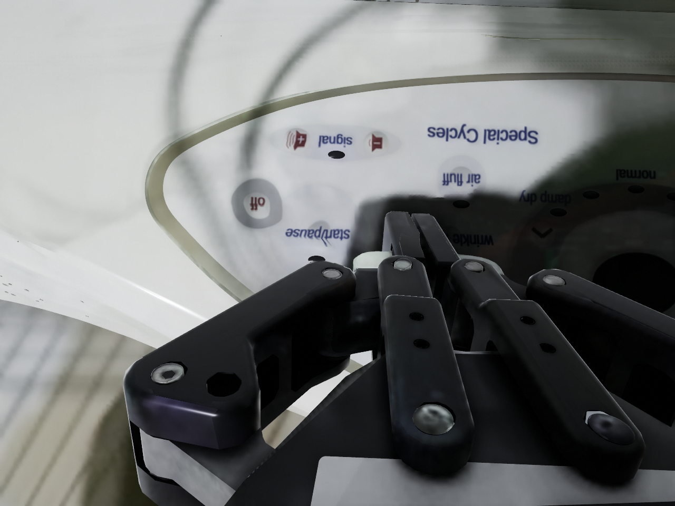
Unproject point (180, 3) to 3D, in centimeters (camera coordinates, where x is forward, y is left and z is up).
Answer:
(19.0, 5.9, 9.3)

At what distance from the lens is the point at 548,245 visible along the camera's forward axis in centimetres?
18.8

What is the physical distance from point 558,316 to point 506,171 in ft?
0.268

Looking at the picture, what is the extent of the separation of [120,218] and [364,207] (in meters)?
0.088

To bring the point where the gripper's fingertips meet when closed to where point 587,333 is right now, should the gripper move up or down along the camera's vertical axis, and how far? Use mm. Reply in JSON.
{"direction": "down", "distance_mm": 24}

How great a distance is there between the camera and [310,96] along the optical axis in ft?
0.618

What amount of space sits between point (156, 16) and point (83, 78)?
36mm

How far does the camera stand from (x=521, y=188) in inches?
7.42

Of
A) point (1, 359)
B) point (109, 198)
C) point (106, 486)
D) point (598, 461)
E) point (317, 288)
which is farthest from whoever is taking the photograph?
point (1, 359)

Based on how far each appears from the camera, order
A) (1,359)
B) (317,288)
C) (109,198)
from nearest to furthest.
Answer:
(317,288)
(109,198)
(1,359)

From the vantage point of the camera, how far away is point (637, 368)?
114 millimetres

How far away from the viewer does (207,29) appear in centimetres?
19.0

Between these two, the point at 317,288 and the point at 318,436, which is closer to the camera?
the point at 318,436

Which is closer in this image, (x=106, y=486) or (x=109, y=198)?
(x=109, y=198)

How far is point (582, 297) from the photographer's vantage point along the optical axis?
11.7 cm

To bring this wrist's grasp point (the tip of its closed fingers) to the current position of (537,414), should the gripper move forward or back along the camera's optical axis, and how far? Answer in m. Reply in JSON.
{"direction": "back", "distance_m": 0.090}

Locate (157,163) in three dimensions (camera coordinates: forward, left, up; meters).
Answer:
(0.184, 0.065, 0.032)

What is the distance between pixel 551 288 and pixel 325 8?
0.135m

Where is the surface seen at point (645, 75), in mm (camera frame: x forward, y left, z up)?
(193, -117, 67)

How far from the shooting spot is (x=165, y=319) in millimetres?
186

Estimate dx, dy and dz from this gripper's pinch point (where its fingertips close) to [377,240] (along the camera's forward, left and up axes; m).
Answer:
(0.013, 0.009, 0.001)

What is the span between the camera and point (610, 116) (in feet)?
0.627

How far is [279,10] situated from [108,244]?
0.107 meters

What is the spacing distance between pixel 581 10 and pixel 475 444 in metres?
0.183

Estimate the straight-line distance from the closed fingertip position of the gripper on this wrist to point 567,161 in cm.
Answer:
7.1

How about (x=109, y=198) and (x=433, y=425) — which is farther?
(x=109, y=198)

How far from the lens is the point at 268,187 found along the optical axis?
18.5 centimetres
